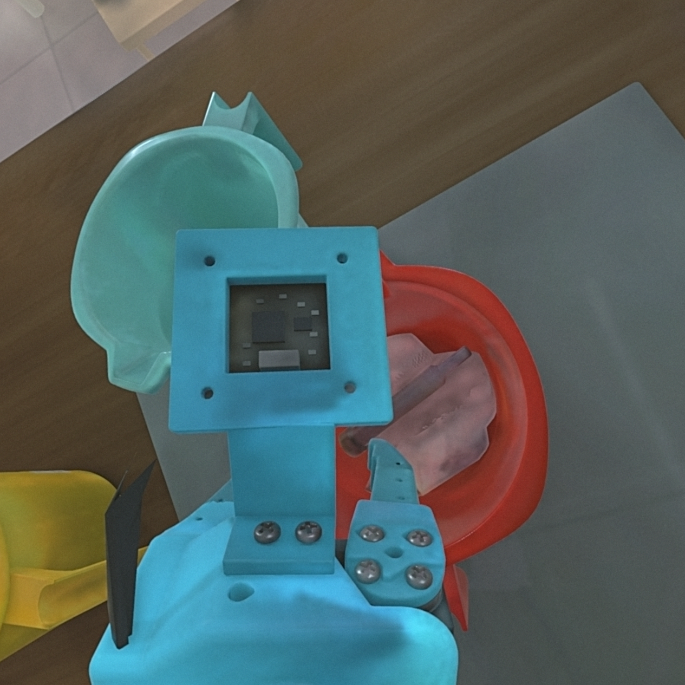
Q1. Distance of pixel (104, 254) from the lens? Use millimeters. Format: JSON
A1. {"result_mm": 272}

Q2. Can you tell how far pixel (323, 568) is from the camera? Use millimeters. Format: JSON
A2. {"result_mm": 93}

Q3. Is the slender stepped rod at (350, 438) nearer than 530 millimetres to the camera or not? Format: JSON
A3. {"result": true}

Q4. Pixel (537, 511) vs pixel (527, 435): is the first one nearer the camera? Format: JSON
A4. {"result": false}

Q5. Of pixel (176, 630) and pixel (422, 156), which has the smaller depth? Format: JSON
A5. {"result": "pixel (176, 630)"}

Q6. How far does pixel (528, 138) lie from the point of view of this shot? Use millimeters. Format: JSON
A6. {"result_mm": 323}

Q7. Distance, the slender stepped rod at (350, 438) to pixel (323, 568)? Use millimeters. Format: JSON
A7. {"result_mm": 174}

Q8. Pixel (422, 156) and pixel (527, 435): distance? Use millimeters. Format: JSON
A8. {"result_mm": 225}

